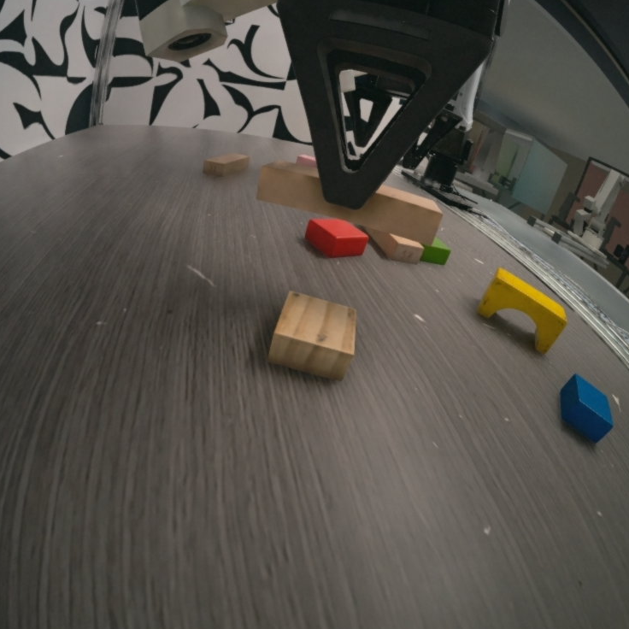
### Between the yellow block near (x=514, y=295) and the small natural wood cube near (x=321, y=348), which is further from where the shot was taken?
The yellow block.

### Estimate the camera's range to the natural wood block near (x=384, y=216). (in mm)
121 mm.

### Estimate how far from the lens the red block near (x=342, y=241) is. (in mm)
198 mm.

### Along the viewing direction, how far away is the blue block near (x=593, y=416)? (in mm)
116 mm.

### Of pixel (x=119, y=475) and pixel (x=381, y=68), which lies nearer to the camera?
Pixel (x=119, y=475).

